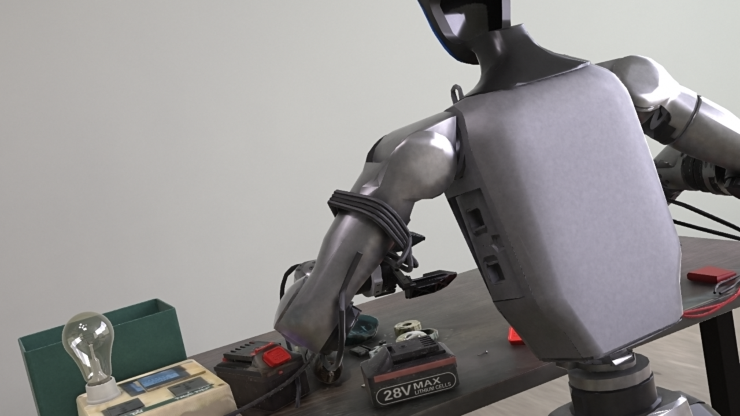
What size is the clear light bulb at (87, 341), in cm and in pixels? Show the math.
Actual size ≈ 8.7 cm
Opposite edges: (87, 311), (87, 383)
Size in pixels = 383 - 311 = 72 px
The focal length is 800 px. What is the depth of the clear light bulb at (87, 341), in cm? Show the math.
Depth = focal length · actual size / size in pixels = 800 · 8.7 / 72 = 96.7 cm
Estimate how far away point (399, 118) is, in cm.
265.9
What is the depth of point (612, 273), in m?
0.789
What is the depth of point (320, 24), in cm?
253.4
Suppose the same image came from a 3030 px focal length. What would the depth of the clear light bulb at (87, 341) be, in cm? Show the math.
Depth = focal length · actual size / size in pixels = 3030 · 8.7 / 72 = 366.1 cm
